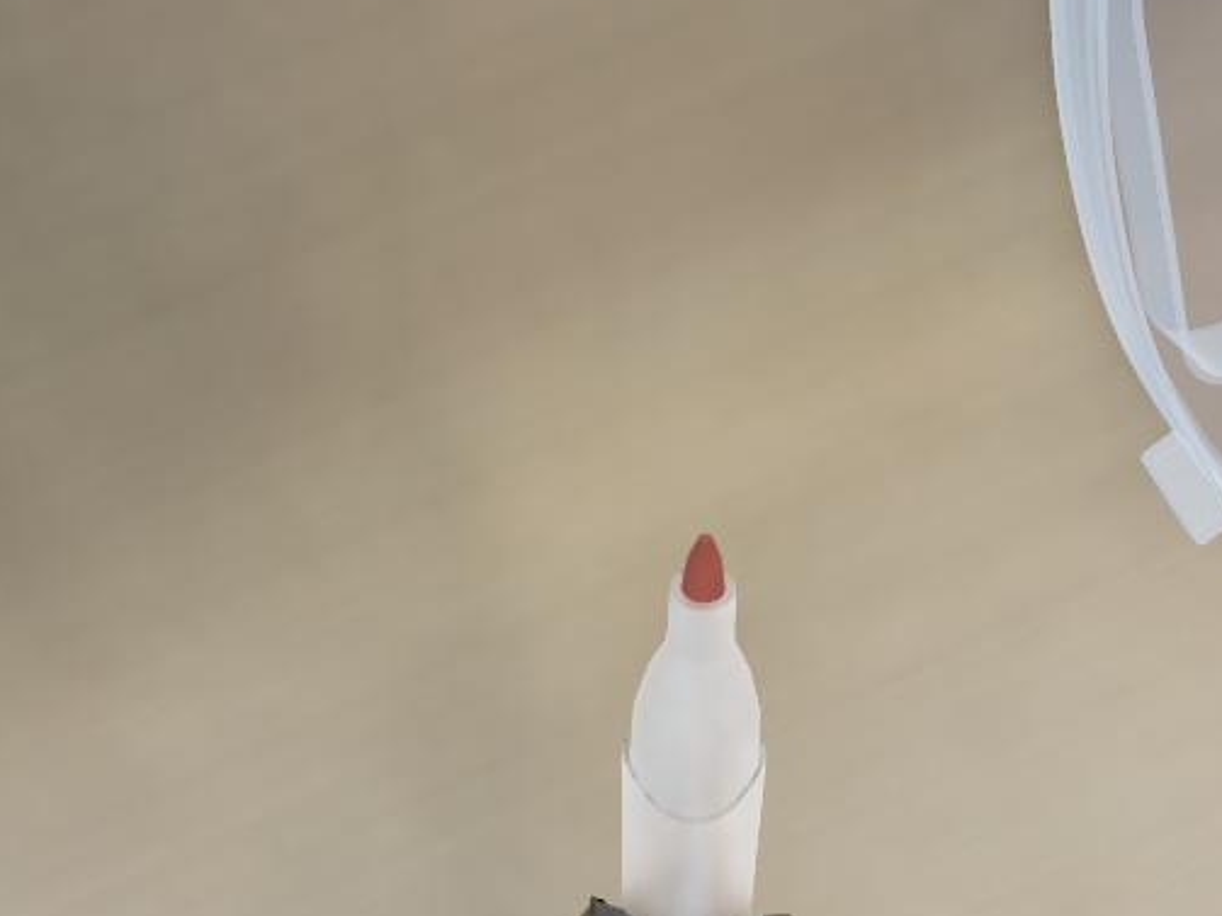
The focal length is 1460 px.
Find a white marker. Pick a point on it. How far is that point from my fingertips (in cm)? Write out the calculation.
Where the fingertips would meet: at (686, 900), depth: about 13.9 cm
White marker: at (691, 710), depth: about 11.5 cm
Forward = object depth - fingertip depth = 11.5 - 13.9 = -2.4 cm
Right of the fingertips: about 0.1 cm
Down from the fingertips: about -2.0 cm
Distance = sqrt(forward^2 + right^2 + down^2) = sqrt((-2.4)^2 + 0.1^2 + (-2.0)^2) = 3.1 cm
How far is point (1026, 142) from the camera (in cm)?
17.0
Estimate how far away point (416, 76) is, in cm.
14.3
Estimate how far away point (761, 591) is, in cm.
20.2
